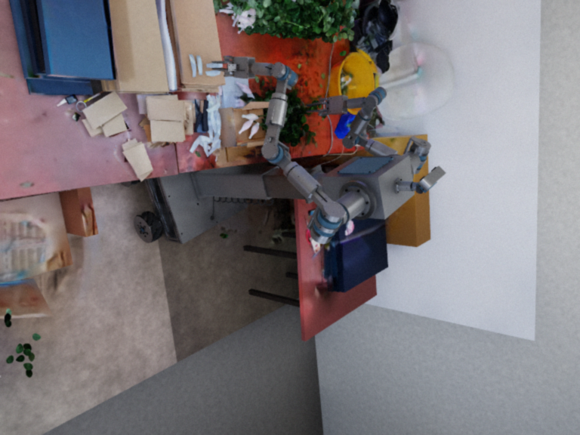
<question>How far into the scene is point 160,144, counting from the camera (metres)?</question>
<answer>About 1.95m.</answer>
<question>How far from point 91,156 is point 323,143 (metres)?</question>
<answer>About 1.44m.</answer>
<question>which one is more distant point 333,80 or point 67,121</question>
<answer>Point 333,80.</answer>
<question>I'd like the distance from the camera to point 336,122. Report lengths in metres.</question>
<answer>About 2.88m.</answer>
